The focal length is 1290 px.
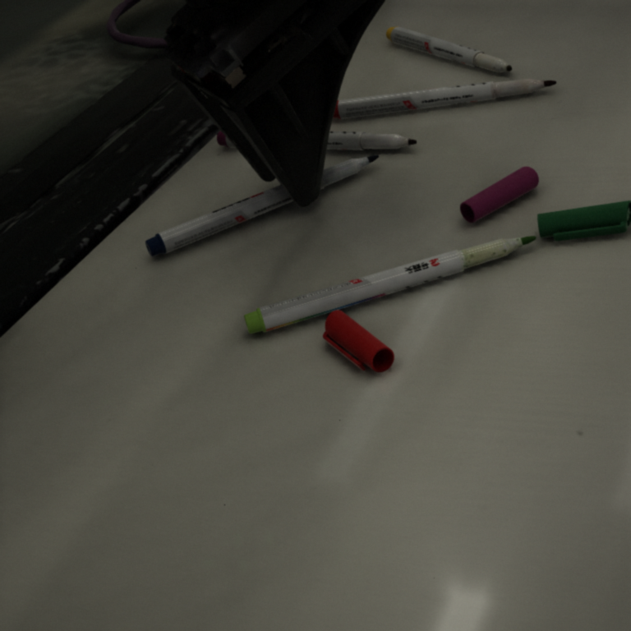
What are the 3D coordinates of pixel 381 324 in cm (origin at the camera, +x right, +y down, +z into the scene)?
(2.9, 0.4, 55.8)

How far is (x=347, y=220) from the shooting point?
65.4 cm

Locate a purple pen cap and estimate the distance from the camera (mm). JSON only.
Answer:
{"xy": [521, 184], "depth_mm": 624}

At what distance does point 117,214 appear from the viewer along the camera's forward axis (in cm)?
71.4

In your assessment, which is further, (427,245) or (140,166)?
(140,166)

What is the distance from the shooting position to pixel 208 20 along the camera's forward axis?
2.047 ft

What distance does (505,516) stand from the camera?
1.418ft

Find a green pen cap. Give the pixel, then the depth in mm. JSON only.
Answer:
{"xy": [579, 219], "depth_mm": 578}

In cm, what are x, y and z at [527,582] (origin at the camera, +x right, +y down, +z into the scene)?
(6.6, 8.3, 40.3)

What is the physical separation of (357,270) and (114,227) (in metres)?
0.170

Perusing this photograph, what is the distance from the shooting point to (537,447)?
0.460 m

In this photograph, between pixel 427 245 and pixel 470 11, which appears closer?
pixel 427 245

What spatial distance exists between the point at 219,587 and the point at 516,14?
545mm

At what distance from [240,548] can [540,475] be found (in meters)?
0.107

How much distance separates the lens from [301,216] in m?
0.670

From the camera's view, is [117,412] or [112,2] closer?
[117,412]

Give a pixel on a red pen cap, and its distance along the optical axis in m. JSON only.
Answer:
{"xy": [369, 347], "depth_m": 0.524}

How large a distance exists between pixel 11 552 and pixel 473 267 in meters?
0.238

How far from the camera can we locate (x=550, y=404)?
48.0 cm

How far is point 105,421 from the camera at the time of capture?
542mm
